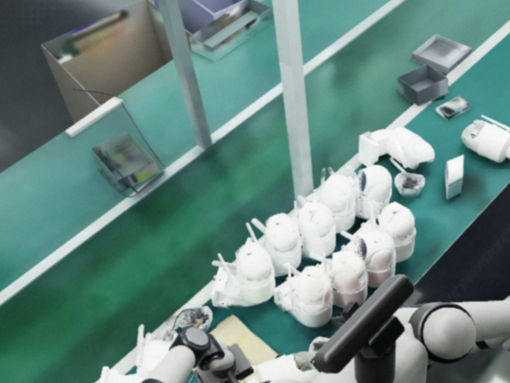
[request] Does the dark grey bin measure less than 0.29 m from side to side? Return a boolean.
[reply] True
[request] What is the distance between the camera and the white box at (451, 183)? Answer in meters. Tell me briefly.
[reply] About 1.99 m from the camera.
